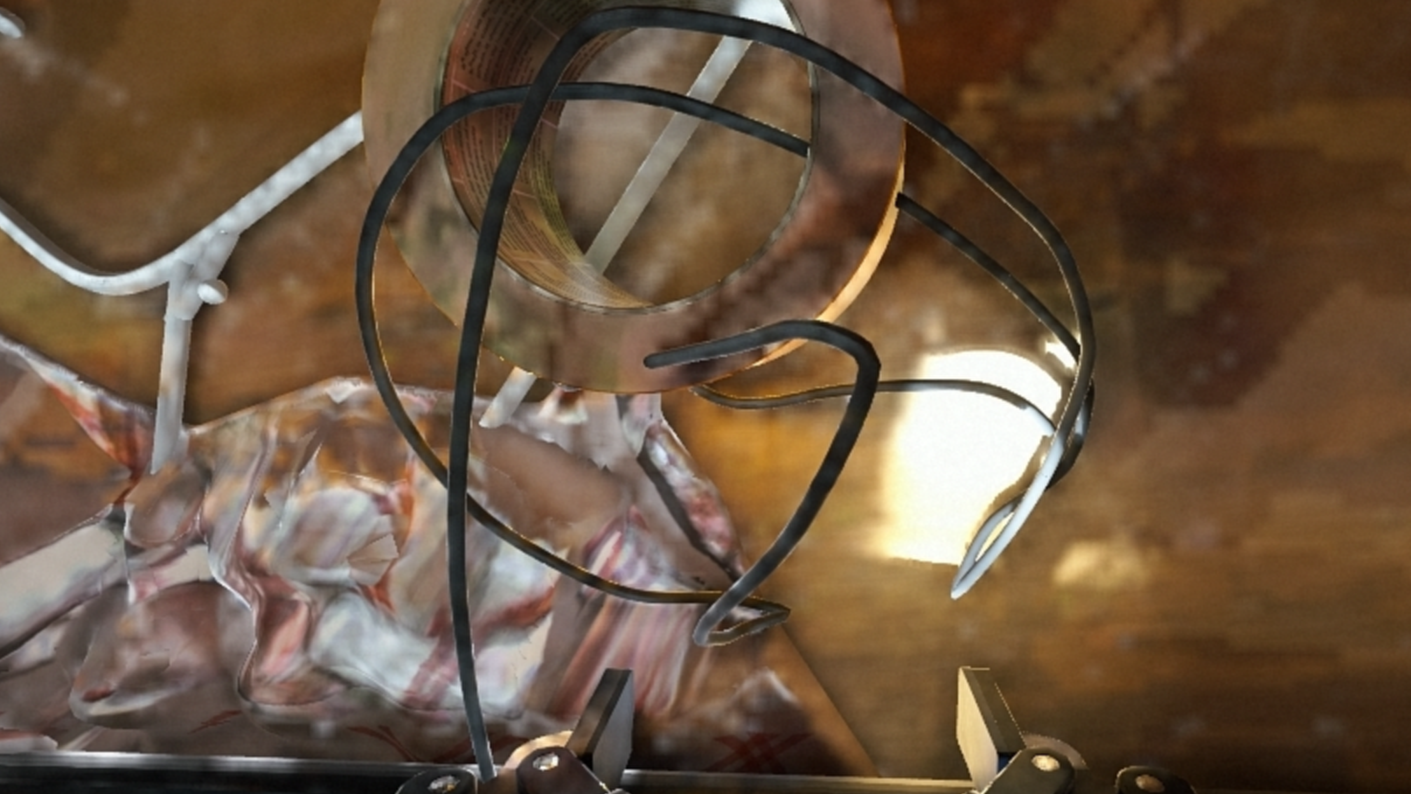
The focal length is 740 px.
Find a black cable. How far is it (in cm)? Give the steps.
Location: (869, 86)
Opposite edges: (582, 18), (791, 552)
Size in the image = sqrt((791 - 582)**2 + (552 - 18)**2) = 573 px
Physical size ~ 9.2 cm
Distance from the camera = focal length * physical size / size in the image = 740 * 9.2 / 573 = 11.9 cm
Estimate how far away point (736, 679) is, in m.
0.20
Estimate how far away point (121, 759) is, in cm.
19.6
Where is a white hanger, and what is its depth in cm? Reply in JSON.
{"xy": [201, 264], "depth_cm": 21.9}
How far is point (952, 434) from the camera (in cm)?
20.0
